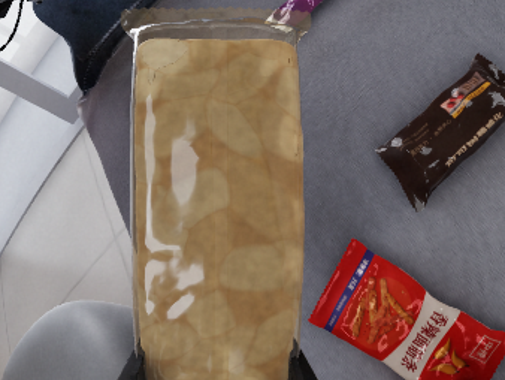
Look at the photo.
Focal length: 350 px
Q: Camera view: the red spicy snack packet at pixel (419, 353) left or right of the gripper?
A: right
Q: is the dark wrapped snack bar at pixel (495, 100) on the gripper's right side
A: yes
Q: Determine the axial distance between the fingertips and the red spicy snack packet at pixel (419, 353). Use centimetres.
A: 3.9 cm
